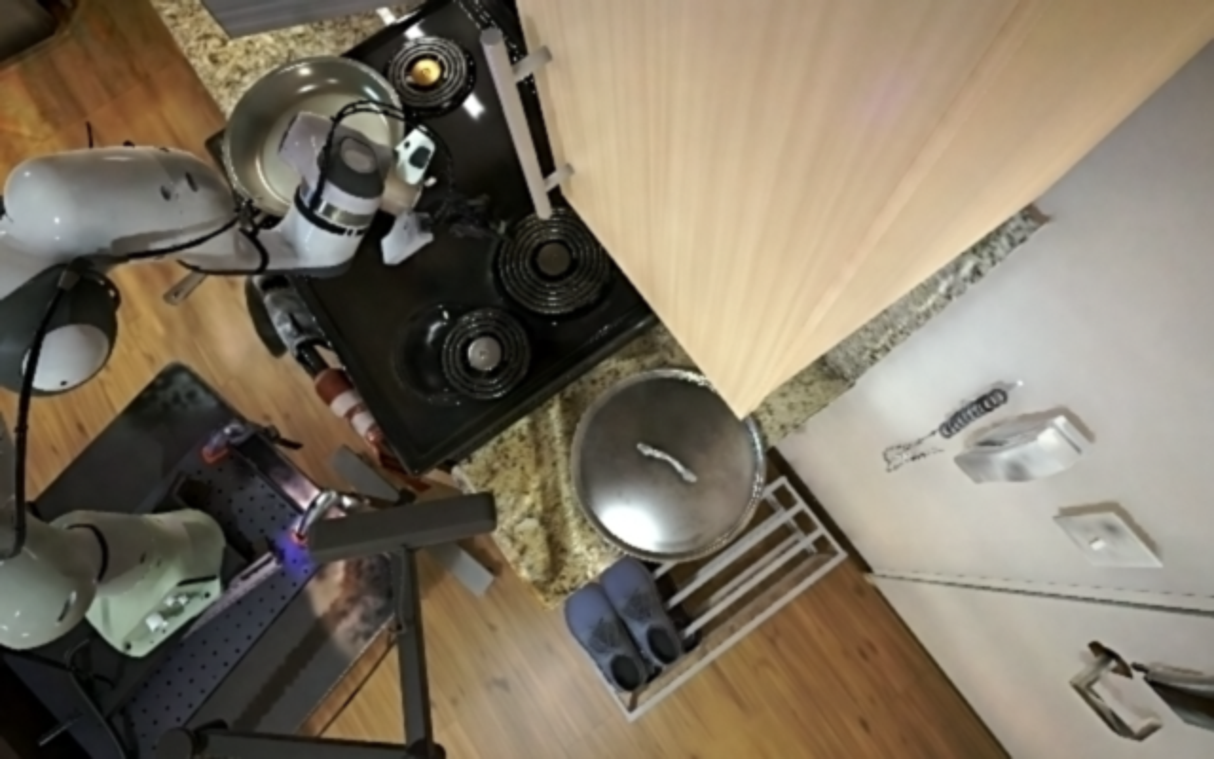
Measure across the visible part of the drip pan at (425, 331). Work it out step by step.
Physical size ≈ 17.5 cm
Edges: (431, 404), (435, 301)
Apparent size = √((435 − 431)² + (404 − 301)²) = 103 px
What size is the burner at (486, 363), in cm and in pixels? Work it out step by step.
Physical size ≈ 14.8 cm
Edges: (486, 309), (486, 398)
Apparent size = 398 − 309 = 89 px
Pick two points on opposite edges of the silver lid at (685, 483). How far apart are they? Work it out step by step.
Physical size ≈ 31.4 cm
Edges: (591, 404), (741, 530)
Apparent size = √((741 − 591)² + (530 − 404)²) = 196 px
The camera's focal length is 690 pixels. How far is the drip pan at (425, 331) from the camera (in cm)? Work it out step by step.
Depth = focal length × physical size / apparent size = 690 × 17.5 / 103 = 117.2 cm
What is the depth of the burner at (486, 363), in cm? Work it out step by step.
Depth = focal length × physical size / apparent size = 690 × 14.8 / 89 = 114.7 cm
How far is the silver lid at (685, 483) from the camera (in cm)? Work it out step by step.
Depth = focal length × physical size / apparent size = 690 × 31.4 / 196 = 110.5 cm
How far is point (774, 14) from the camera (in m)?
0.204
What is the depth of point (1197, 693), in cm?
77.9
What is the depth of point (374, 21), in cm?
138.3
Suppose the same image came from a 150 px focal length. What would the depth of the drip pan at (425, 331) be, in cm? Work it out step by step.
Depth = focal length × physical size / apparent size = 150 × 17.5 / 103 = 25.5 cm
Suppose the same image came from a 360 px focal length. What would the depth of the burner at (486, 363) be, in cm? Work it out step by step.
Depth = focal length × physical size / apparent size = 360 × 14.8 / 89 = 59.9 cm
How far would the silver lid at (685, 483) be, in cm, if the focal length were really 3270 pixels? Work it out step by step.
Depth = focal length × physical size / apparent size = 3270 × 31.4 / 196 = 523.9 cm
